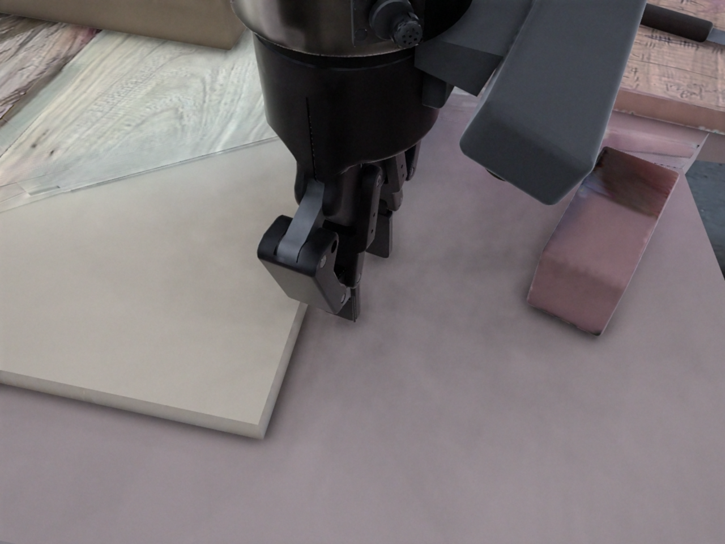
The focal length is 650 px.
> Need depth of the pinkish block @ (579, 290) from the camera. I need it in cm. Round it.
34 centimetres
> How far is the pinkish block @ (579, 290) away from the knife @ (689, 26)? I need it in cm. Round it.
28 centimetres
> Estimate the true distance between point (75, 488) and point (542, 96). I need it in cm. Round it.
28 centimetres
